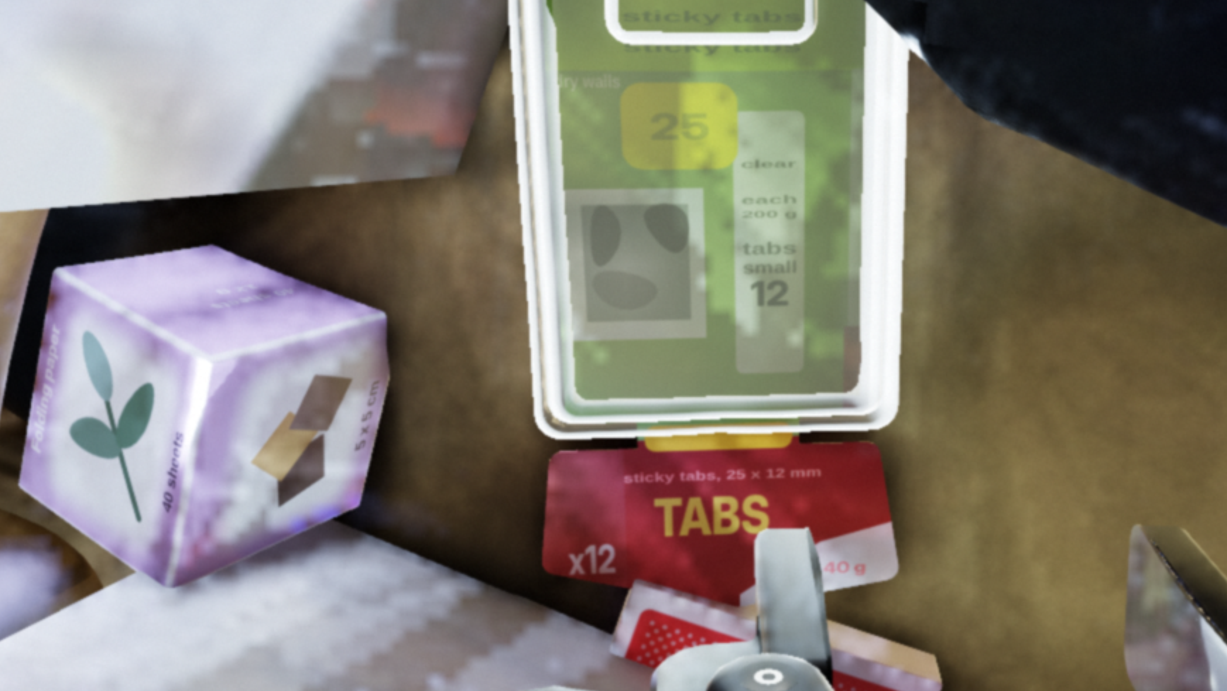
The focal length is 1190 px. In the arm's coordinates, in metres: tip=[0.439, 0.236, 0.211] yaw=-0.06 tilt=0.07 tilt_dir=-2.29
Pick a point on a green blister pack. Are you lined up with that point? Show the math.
Green blister pack: pixel (685, 153)
Spot straight below the gripper: (883, 291)
Error right in the image: about -0.051 m
Error up in the image: about 0.038 m
Image right, in the arm's axes = (cos(yaw), sin(yaw)) = (cos(-0.06), sin(-0.06)) = (0.998, -0.060)
Image up, in the arm's axes = (-sin(yaw), cos(yaw)) = (0.060, 0.998)
Move = error right * image right + error up * image up = -0.051 * (0.998, -0.060) + 0.038 * (0.060, 0.998) = (-0.049, 0.041) m
Target = tip + move = (0.439, 0.236) + (-0.049, 0.041) = (0.390, 0.277) m
Distance to move = sqrt((-0.049)^2 + 0.041^2) = 0.064 m
Lined up (within 0.02 m)? 0.064 >= 0.02, so no
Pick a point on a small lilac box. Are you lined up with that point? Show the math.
Small lilac box: pixel (243, 410)
Spot straight below the gripper: (883, 291)
Error right in the image: about -0.155 m
Error up in the image: about -0.022 m
Image right, in the arm's axes = (cos(yaw), sin(yaw)) = (cos(-0.06), sin(-0.06)) = (0.998, -0.060)
Image up, in the arm's axes = (-sin(yaw), cos(yaw)) = (0.060, 0.998)
Move = error right * image right + error up * image up = -0.155 * (0.998, -0.060) + (-0.022) * (0.060, 0.998) = (-0.156, -0.013) m
Target = tip + move = (0.439, 0.236) + (-0.156, -0.013) = (0.283, 0.223) m
Distance to move = sqrt((-0.156)^2 + (-0.013)^2) = 0.157 m
Lined up (within 0.02 m)? 0.157 >= 0.02, so no
